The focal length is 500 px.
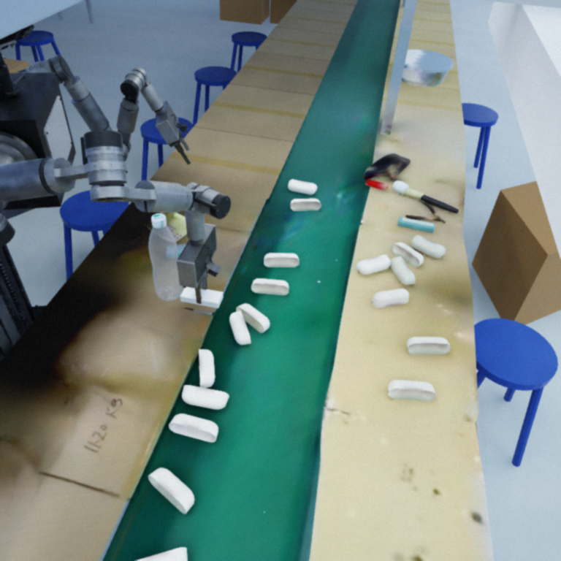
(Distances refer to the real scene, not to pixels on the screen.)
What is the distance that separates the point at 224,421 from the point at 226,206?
1.610 ft

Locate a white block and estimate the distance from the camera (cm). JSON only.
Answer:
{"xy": [187, 295], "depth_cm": 132.0}

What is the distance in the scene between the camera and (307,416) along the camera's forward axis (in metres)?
1.171

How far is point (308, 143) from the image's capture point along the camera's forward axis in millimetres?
2191

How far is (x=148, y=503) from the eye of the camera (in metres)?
1.005

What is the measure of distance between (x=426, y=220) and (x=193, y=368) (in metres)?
0.982

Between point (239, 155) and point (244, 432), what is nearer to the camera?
point (244, 432)

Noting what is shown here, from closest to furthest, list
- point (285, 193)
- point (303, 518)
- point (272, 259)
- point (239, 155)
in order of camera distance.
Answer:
point (303, 518) < point (272, 259) < point (285, 193) < point (239, 155)

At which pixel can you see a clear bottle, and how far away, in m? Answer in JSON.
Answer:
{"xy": [164, 279], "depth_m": 1.339}

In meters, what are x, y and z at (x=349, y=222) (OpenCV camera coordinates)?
(0.243, -0.204, 1.760)

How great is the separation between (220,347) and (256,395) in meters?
0.177

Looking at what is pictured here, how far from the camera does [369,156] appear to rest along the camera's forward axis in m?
2.125

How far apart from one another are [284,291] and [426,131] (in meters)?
1.256

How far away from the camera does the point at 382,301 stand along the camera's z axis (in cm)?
140.5

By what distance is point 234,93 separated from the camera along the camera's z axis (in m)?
2.521

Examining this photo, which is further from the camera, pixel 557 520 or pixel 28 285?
pixel 28 285

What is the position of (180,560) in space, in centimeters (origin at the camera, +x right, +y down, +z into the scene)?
(-17.9, 50.3, 89.9)

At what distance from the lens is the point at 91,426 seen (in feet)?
3.623

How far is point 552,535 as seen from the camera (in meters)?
1.715
